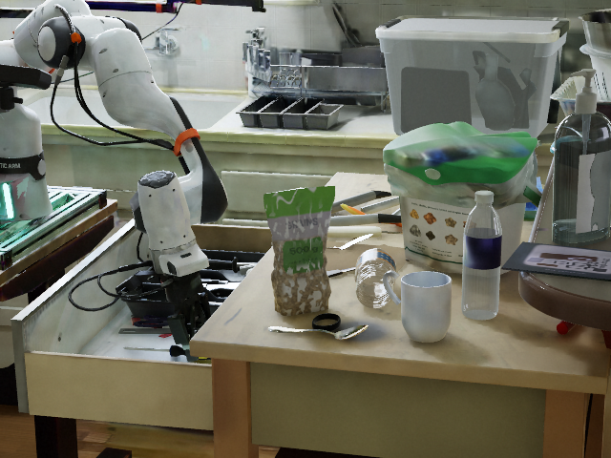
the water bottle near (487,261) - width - 0.06 m.
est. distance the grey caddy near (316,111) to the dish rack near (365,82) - 0.17 m.
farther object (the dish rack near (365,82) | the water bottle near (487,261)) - The dish rack.
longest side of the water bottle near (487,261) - 0.22 m.
